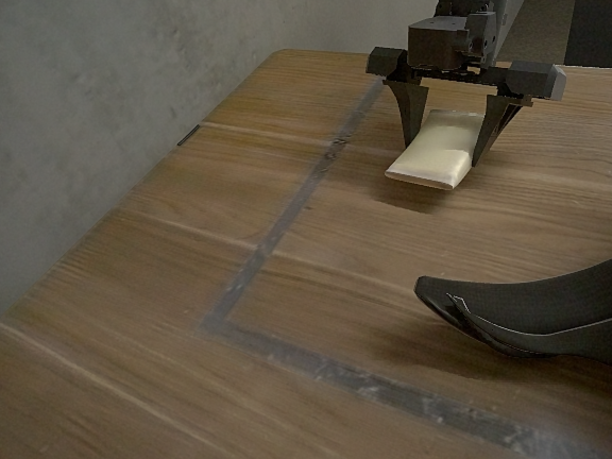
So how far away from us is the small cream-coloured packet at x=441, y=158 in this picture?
0.438 metres
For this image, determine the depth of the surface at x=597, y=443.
0.282 metres
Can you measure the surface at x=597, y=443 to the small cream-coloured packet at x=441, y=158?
0.267 metres
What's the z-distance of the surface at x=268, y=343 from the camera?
0.395 metres
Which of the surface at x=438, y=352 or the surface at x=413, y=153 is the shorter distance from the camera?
the surface at x=438, y=352
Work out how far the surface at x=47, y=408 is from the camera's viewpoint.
0.407 metres
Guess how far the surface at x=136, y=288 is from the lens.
0.478 metres
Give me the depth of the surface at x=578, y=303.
0.325 metres
